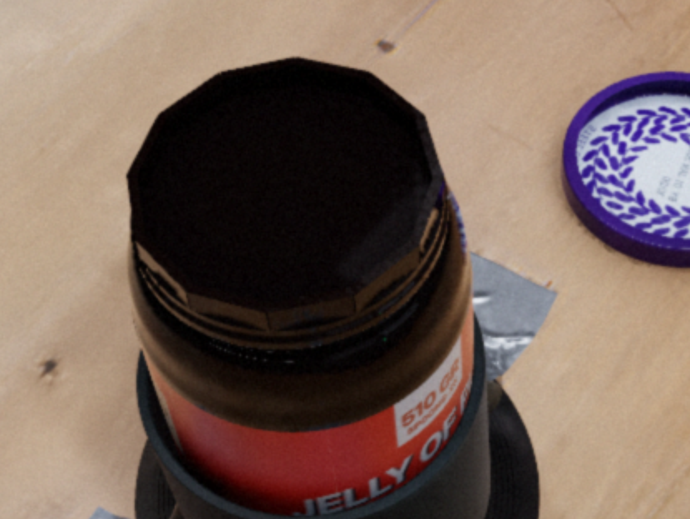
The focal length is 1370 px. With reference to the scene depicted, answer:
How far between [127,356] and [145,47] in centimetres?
12.1

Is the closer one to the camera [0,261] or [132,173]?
[132,173]

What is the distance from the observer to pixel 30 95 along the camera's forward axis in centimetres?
45.1

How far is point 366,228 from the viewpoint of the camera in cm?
25.5

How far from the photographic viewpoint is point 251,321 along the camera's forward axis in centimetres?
24.4

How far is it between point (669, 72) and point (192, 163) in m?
0.206

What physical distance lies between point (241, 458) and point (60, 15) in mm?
242

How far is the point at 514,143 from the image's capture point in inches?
16.77

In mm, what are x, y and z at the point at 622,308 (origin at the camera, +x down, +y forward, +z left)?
(14, 391, -77)

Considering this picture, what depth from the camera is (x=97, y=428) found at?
380mm

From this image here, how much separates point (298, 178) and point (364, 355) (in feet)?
0.120

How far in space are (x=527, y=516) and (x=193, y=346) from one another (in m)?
0.133

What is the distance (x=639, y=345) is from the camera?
1.261ft

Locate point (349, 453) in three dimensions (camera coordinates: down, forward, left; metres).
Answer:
(0.038, 0.275, -0.001)

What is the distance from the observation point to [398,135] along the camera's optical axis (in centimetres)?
26.7

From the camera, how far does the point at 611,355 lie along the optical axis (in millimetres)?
383

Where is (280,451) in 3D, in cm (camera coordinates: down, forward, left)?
(3.8, 27.2, 1.3)

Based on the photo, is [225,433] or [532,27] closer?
[225,433]

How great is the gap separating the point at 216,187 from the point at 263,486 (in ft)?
0.218

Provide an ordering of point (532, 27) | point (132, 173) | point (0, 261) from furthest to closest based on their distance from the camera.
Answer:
point (532, 27) > point (0, 261) > point (132, 173)

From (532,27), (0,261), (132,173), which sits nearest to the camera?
(132,173)

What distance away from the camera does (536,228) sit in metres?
0.408
